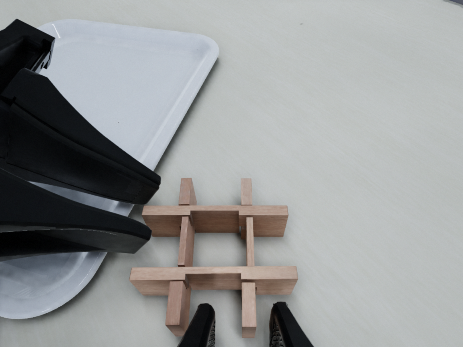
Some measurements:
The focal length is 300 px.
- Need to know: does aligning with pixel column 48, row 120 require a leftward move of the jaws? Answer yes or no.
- Yes.
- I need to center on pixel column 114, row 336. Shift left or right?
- Pixel column 114, row 336? left.
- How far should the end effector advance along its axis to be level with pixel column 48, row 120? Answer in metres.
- 0.02 metres or so.
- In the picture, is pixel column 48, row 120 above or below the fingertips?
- In the picture, pixel column 48, row 120 is above the fingertips.
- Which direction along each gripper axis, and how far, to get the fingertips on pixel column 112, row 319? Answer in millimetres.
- The hand-frame displacement from the fingertips to pixel column 112, row 319 is 62 millimetres left, 12 millimetres down and 14 millimetres forward.
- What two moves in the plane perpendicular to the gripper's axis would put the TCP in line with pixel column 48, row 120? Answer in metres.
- The gripper should go 0.08 metres left and 0.08 metres up.
